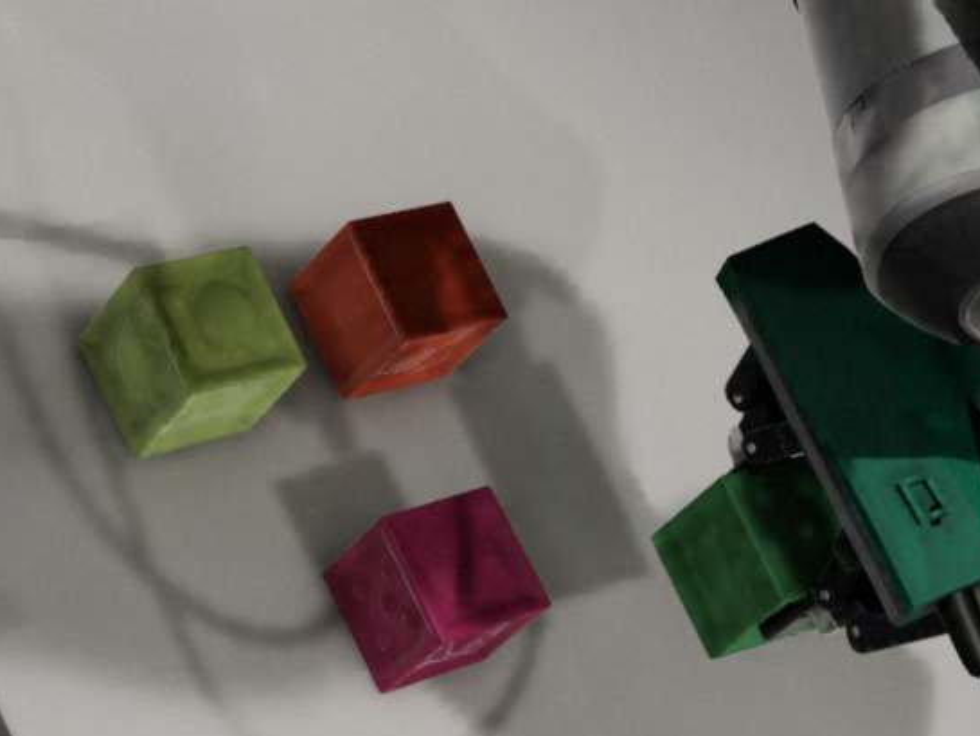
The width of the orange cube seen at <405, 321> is 0.07m.
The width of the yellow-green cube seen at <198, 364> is 0.07m.
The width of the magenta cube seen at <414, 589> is 0.07m.
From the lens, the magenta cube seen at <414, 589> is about 1.31m away.
